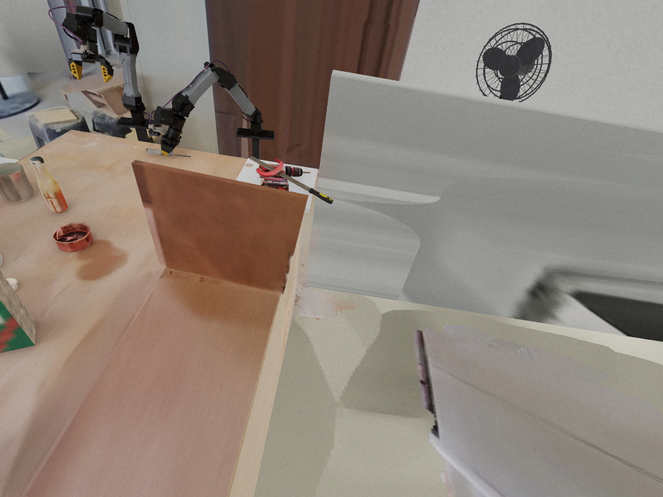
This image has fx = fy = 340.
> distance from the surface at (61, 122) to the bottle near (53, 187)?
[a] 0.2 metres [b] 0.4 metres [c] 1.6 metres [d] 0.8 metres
[c] 1.6 metres
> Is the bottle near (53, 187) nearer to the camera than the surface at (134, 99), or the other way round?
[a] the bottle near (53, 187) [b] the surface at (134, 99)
[a] the bottle near (53, 187)
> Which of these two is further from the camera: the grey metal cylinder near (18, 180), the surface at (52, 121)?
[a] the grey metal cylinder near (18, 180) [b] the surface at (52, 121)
[b] the surface at (52, 121)
